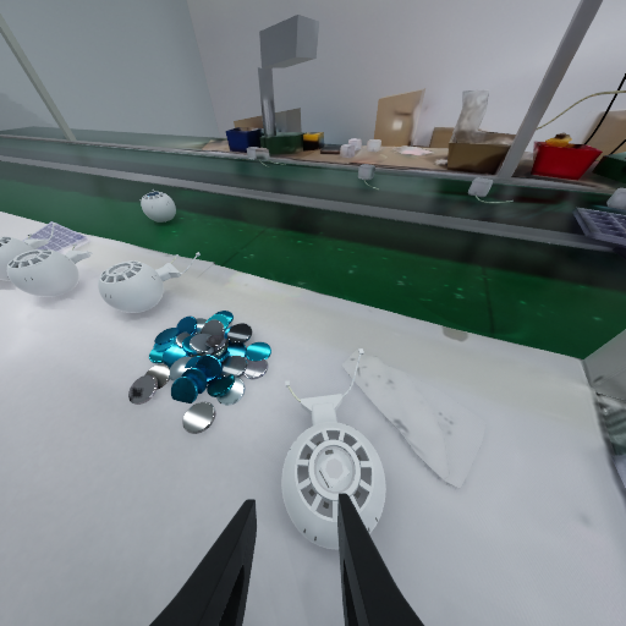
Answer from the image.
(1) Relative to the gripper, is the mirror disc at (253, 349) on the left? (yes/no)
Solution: Yes
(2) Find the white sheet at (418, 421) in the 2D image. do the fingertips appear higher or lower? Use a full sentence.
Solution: The fingertips are lower in the 2D image.
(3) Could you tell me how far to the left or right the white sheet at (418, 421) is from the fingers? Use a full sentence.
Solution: The lateral move that lines the hand up with the white sheet at (418, 421) is 9.6 cm right.
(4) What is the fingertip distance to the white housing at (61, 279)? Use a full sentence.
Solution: The distance from the fingertips to the white housing at (61, 279) is 42.0 cm.
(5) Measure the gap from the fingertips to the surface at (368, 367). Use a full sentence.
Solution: Measured from the fingertips, the surface at (368, 367) is 17.2 cm away.
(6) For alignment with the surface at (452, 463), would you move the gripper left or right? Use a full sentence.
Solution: To reach the surface at (452, 463), the hand has to go right.
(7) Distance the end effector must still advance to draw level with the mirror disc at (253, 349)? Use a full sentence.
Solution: The along-axis distance from the fingertips to the mirror disc at (253, 349) works out to 17.9 cm.
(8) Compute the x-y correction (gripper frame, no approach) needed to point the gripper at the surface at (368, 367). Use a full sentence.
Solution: The alignment correction needed for the surface at (368, 367) in gripper coordinates is 6.2 cm right and 2.0 cm down.
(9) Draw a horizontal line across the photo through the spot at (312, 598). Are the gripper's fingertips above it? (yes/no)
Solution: Yes.
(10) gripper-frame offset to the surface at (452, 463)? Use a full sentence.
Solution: The hand-frame displacement from the fingertips to the surface at (452, 463) is 11.2 cm right, 6.7 cm down and 8.8 cm forward.
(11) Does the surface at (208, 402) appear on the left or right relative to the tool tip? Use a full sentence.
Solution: To bring the tool in line with the surface at (208, 402), nudge it left.
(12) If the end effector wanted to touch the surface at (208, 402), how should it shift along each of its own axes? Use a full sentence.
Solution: The hand-frame displacement from the fingertips to the surface at (208, 402) is 9.0 cm left, 4.2 cm down and 13.0 cm forward.
